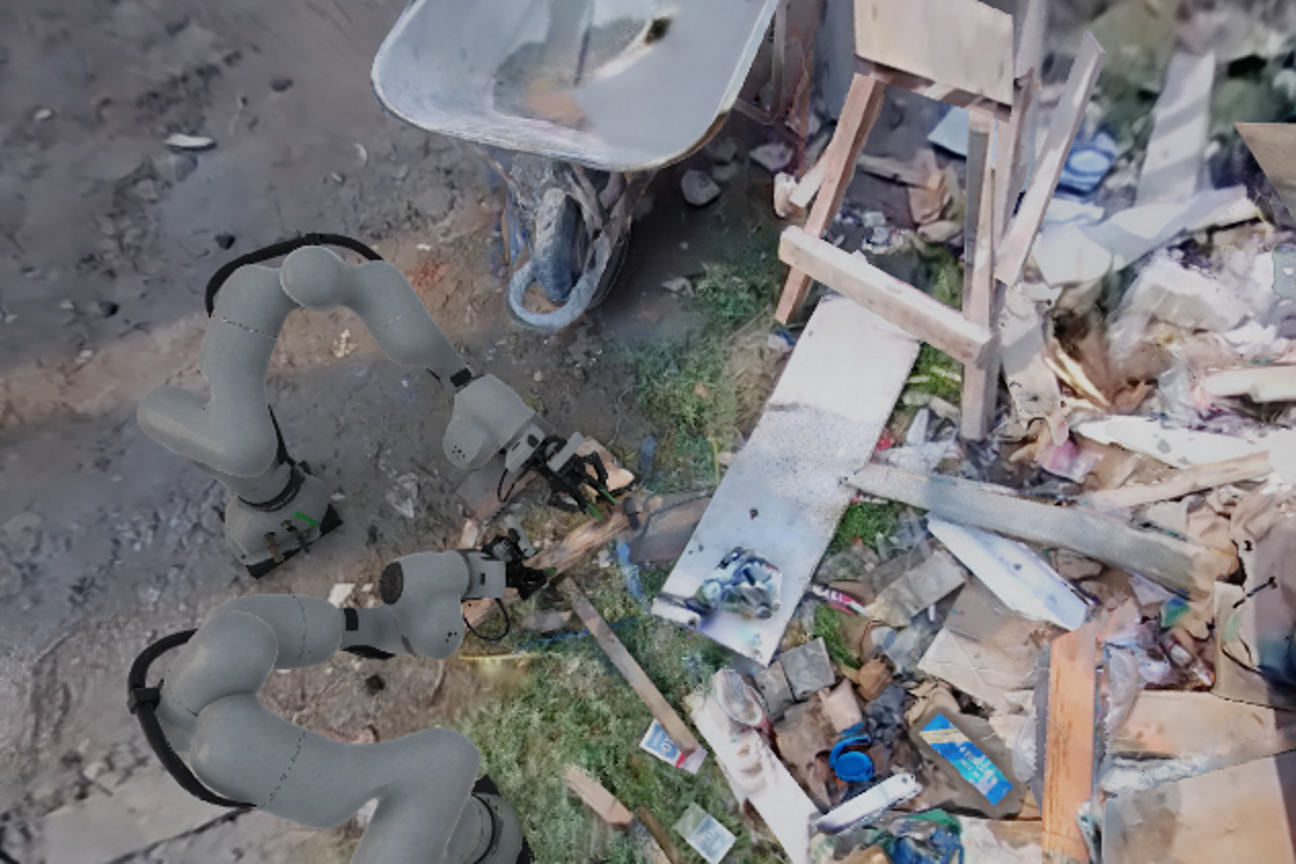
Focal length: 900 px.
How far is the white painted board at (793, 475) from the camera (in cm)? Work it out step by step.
True size ≈ 23.6 cm
Endpoints: (739, 447), (845, 502)
Apparent size = sqrt((845 - 739)^2 + (502 - 447)^2) = 119 px
Distance = focal length * true size / apparent size = 900 * 23.6 / 119 = 178.5 cm
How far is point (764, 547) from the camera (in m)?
1.676
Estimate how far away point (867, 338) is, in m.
1.857
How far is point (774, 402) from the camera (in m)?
1.818
